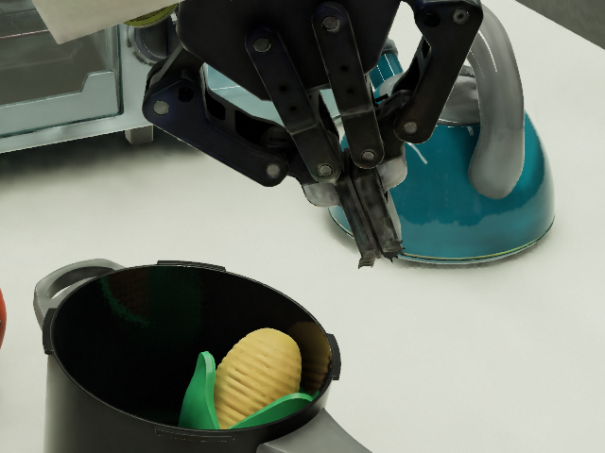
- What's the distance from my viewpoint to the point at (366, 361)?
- Around 822 millimetres
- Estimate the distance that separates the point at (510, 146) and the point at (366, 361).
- Around 141 millimetres
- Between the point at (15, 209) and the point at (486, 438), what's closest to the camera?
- The point at (486, 438)
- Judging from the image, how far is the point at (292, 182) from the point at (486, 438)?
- Around 265 millimetres
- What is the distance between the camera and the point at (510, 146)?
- Around 875 millimetres
